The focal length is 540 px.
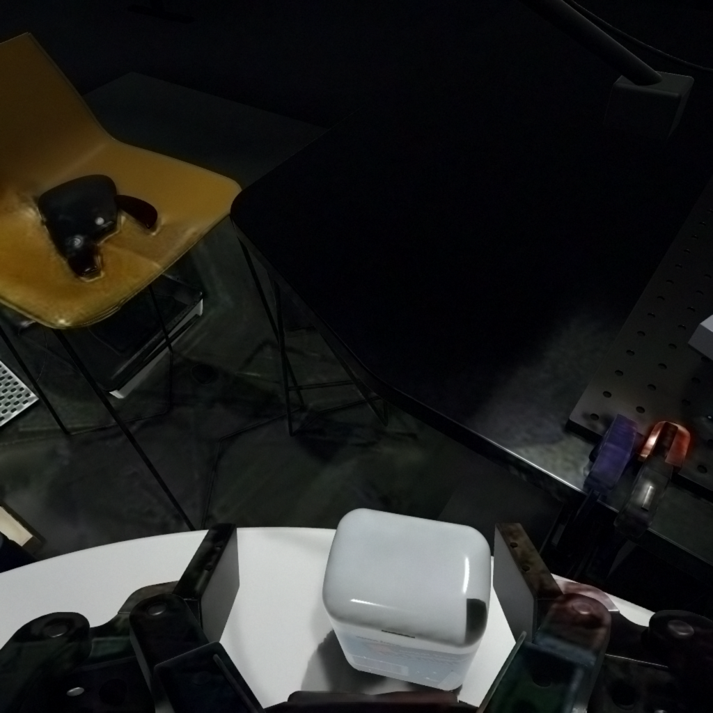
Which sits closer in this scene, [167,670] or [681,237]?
[167,670]

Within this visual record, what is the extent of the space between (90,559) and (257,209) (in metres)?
0.436

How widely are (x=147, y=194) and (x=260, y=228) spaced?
22.30 inches

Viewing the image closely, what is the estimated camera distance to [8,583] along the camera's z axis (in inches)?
11.67

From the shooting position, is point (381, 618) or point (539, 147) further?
point (539, 147)

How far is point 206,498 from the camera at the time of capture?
4.713ft

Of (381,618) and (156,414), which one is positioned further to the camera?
(156,414)

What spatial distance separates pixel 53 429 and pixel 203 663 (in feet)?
5.837

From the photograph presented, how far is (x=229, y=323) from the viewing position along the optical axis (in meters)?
1.869

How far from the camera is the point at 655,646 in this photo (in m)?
0.108

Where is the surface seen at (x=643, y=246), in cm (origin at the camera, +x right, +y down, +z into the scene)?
(29.0, -11.1, 54.6)

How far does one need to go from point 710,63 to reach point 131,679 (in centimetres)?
101.4

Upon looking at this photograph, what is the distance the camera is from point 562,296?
0.508 metres

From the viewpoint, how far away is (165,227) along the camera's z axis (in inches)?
38.73

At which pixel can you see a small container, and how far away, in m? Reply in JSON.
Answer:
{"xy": [381, 620], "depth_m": 0.178}

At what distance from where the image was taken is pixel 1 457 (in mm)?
1573

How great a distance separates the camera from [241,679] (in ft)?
0.297

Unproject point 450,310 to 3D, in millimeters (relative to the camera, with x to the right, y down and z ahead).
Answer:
(88, -43, 506)
